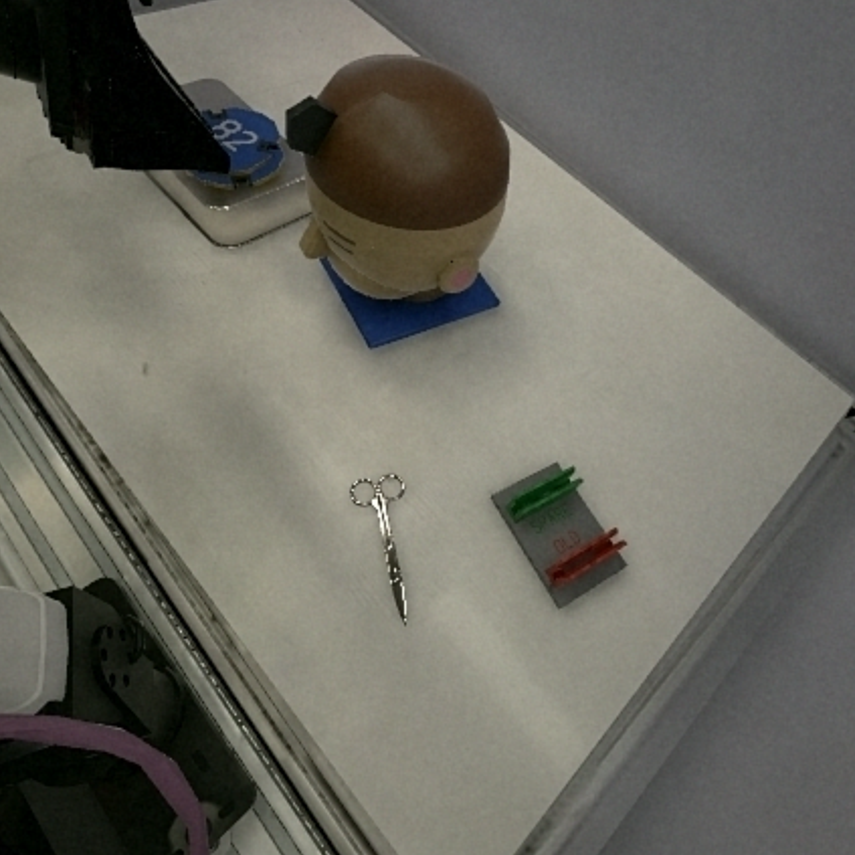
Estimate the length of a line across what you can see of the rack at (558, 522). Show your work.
Physical size ≈ 12.1 cm
Edges: (529, 475), (598, 585)
Size in the image = √((598 - 529)² + (585 - 475)²) = 130 px
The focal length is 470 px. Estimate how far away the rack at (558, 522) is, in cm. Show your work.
Depth = focal length · physical size / size in the image = 470 · 12.1 / 130 = 43.7 cm
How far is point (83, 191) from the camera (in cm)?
55.5
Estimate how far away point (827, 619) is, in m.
0.387
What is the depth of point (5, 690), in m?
0.183
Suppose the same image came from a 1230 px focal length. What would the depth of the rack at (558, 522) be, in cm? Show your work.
Depth = focal length · physical size / size in the image = 1230 · 12.1 / 130 = 114.5 cm
